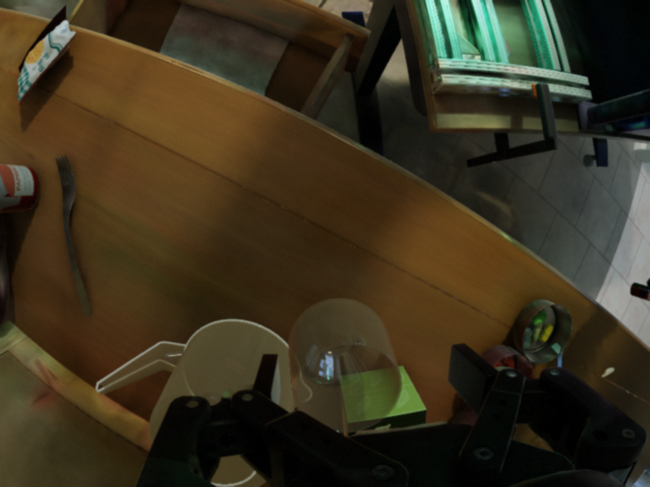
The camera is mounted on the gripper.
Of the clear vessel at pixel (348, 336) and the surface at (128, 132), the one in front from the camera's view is the clear vessel at pixel (348, 336).
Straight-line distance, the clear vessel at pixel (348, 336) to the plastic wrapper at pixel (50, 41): 44 cm.
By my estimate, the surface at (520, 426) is 35 cm from the camera.
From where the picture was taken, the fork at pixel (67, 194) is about 28 cm away.
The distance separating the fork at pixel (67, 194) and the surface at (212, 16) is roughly 43 cm.
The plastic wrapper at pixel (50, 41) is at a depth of 23 cm.
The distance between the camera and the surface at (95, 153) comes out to 28 cm.
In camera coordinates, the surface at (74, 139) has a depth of 28 cm.
